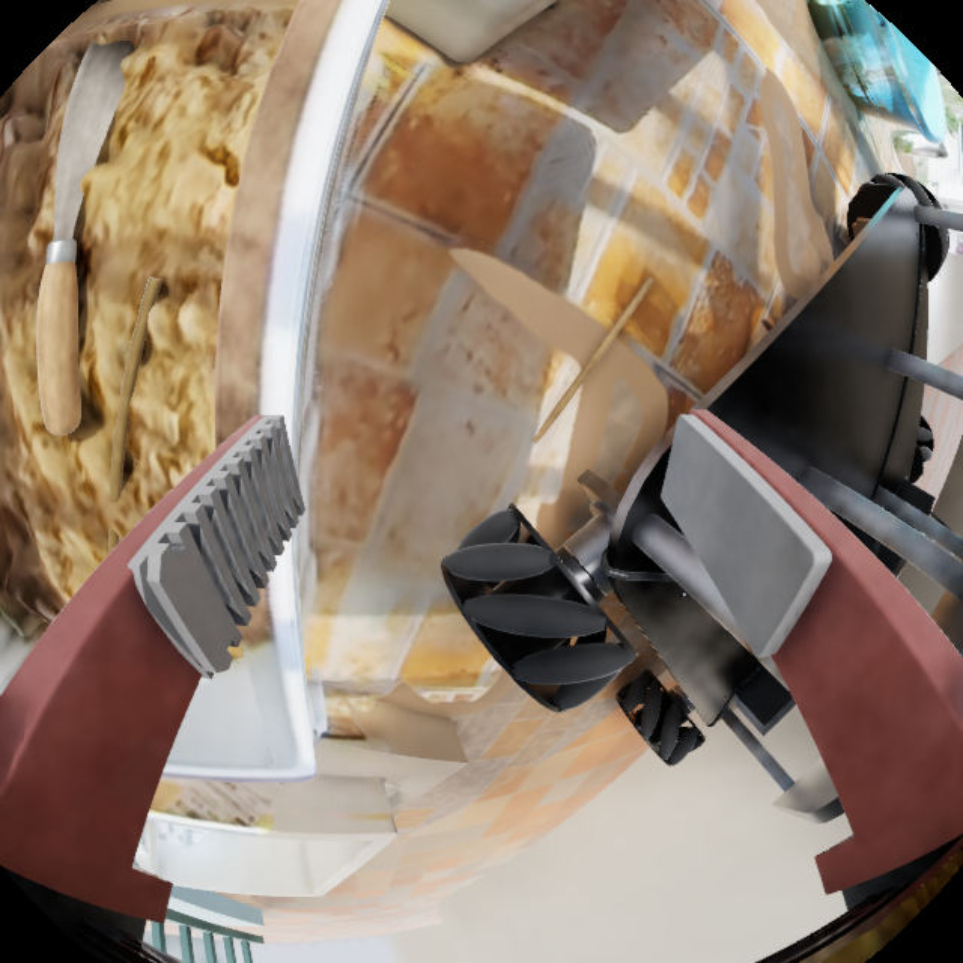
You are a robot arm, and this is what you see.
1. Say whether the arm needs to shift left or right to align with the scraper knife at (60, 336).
left
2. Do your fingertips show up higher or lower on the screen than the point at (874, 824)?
higher
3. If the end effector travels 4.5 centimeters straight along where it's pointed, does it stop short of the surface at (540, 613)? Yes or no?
yes
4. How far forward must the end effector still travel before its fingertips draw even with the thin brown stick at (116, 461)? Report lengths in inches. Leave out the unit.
2.7
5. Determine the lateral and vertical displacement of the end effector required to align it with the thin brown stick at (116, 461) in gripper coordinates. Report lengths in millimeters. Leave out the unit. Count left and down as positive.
[+168, +32]
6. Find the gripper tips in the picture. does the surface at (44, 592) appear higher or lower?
lower
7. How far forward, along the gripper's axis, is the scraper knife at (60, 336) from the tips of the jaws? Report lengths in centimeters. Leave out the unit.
6.0
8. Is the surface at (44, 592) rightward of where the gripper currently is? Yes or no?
no
